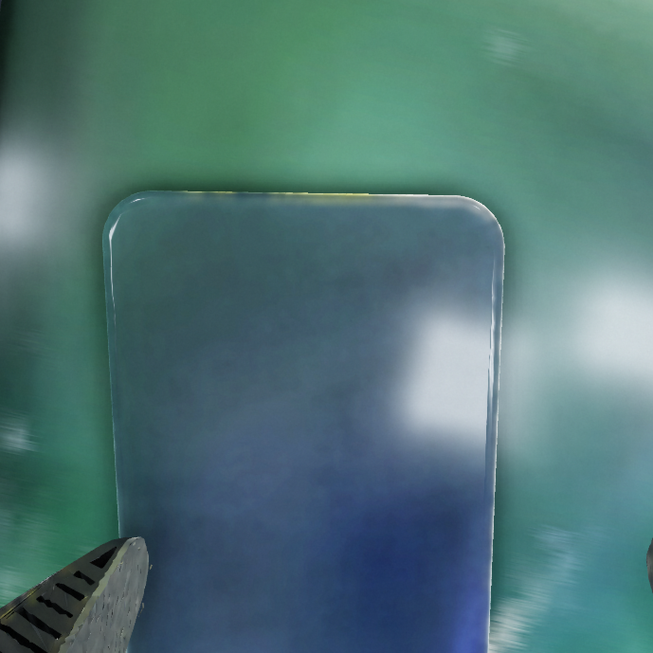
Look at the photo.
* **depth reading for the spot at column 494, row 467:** 4.8 inches
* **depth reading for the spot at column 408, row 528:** 4.8 inches
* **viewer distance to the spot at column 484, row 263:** 4.5 inches
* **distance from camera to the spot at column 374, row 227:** 4.5 inches
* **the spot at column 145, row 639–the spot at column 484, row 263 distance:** 4.1 inches
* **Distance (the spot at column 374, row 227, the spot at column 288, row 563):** 2.8 inches
